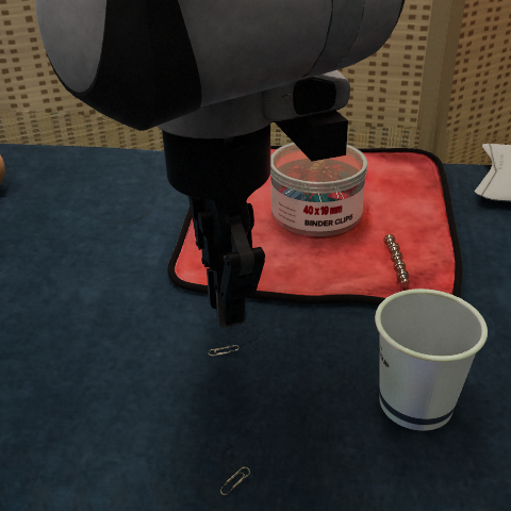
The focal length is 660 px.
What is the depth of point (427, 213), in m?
0.74
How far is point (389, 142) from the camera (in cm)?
143.1
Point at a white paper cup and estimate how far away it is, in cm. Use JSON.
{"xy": [425, 385], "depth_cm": 46.3}
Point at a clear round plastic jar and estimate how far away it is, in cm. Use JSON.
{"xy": [301, 204], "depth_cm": 69.2}
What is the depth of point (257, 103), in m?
0.41
